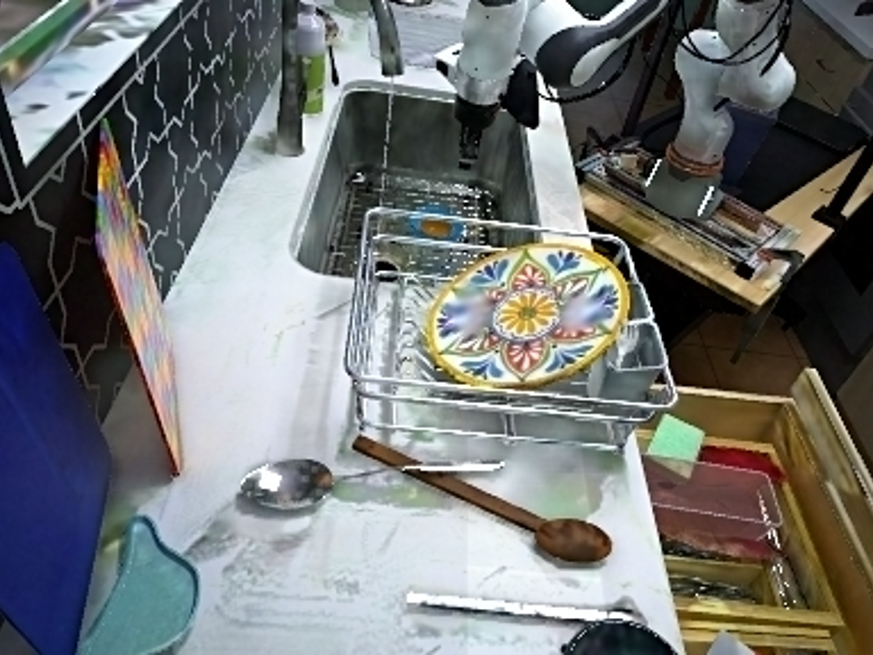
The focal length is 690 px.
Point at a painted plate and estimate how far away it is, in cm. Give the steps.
Position in the image: (560, 319)
Edges: (430, 349), (624, 284)
Size in the image = sqrt((624 - 430)^2 + (349 - 284)^2) = 205 px
Actual size ≈ 26.3 cm
Distance = focal length * actual size / size in the image = 690 * 26.3 / 205 = 88.5 cm
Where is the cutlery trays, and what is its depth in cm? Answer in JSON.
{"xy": [824, 619], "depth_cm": 89.5}
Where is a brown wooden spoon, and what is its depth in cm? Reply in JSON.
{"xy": [558, 540], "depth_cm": 74.6}
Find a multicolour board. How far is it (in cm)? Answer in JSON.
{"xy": [114, 237], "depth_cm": 61.6}
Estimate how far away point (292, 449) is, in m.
0.804
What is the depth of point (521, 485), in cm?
81.1
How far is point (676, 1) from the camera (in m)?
1.696
